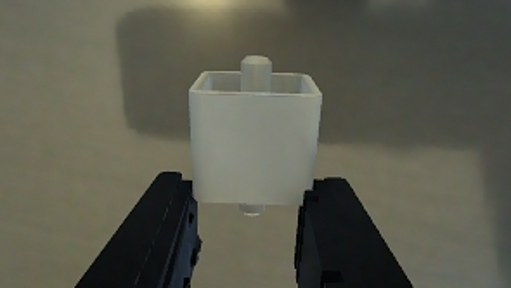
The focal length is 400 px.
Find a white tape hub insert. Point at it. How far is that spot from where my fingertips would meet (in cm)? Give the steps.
Where the fingertips would meet: pixel (251, 219), depth ≈ 6.8 cm
White tape hub insert: pixel (278, 144), depth ≈ 5.7 cm
Ahead = object depth − fingertip depth = 5.7 − 6.8 = -1.1 cm
Right of the fingertips ≈ 0.4 cm
Down from the fingertips ≈ -1.1 cm
Distance = √(ahead² + right² + down²) = √((-1.1)² + 0.4² + (-1.1)²) = 1.6 cm
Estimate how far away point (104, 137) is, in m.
0.182
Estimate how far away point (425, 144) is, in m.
0.182
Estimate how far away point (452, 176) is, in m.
0.189
